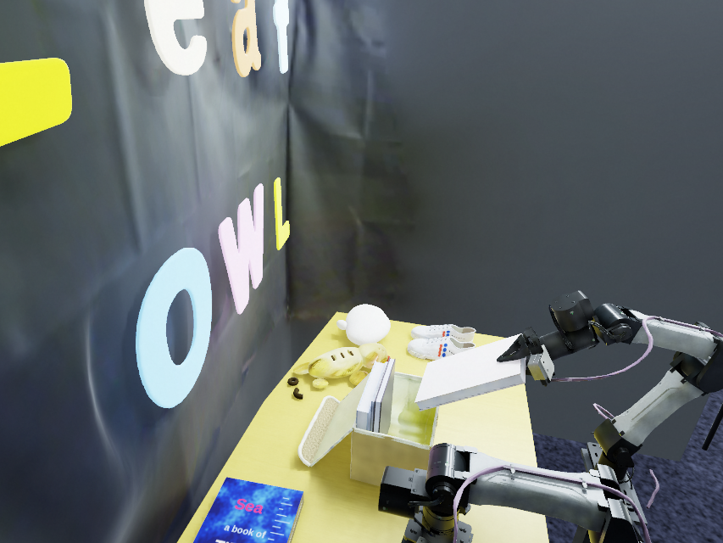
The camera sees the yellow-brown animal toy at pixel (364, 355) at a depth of 1532 mm.
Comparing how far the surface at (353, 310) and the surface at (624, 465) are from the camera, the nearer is the surface at (624, 465).
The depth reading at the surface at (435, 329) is 1724 mm.
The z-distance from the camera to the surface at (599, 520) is 625 mm.
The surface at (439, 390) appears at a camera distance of 1057 mm.
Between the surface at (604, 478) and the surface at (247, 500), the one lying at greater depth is the surface at (247, 500).
